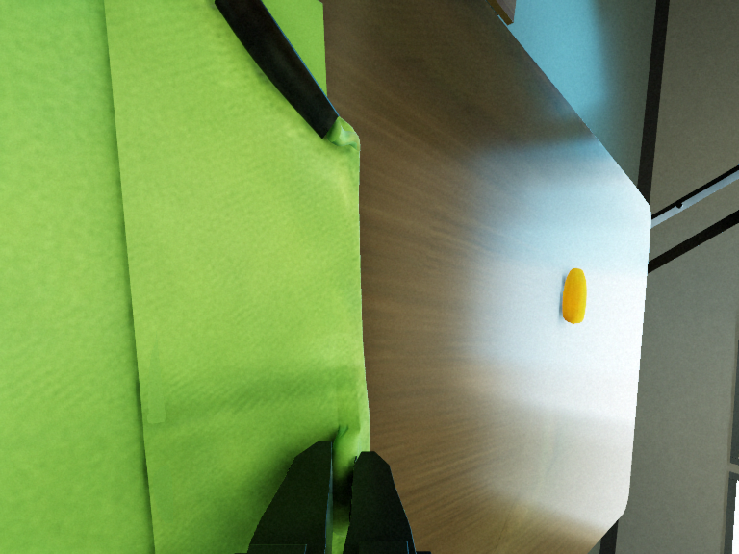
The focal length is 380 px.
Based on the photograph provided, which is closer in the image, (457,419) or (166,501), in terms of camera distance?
(166,501)

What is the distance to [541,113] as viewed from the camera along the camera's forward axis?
28.9 cm

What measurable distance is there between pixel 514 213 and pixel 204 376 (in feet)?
0.74

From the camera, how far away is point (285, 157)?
0.13m

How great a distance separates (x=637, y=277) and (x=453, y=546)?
1.491ft

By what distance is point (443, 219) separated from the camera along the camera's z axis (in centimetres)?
20.9

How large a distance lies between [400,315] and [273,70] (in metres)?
0.12

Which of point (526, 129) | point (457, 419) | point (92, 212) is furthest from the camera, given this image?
point (526, 129)

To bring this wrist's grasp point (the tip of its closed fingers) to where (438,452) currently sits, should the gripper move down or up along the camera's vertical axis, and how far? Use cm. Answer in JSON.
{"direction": "down", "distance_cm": 3.5}

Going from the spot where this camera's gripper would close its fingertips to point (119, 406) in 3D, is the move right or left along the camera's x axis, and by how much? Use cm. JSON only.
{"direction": "left", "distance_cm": 6.1}

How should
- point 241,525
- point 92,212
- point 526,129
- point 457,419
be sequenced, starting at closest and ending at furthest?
point 92,212 < point 241,525 < point 457,419 < point 526,129

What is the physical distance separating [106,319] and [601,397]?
1.577 feet

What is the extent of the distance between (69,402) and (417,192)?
0.16 m

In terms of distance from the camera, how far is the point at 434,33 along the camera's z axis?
19.8cm

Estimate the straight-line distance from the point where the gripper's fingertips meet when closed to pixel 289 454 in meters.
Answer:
0.02

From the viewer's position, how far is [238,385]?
12.2 cm

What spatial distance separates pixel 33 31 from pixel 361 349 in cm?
12.7

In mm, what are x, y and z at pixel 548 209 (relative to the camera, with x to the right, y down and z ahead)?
(145, -55, 306)

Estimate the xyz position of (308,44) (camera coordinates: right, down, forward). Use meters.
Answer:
(-0.023, -0.087, 0.142)

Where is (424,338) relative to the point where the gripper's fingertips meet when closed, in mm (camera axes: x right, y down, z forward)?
(38, -32, 75)

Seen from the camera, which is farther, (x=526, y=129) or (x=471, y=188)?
(x=526, y=129)

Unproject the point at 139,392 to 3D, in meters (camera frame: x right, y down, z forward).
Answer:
(-0.066, 0.033, 0.110)

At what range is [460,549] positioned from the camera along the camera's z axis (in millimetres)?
236

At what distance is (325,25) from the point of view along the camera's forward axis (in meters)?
0.15

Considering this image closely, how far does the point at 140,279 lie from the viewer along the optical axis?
0.11 meters

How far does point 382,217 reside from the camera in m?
0.18

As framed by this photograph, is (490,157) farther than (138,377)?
Yes
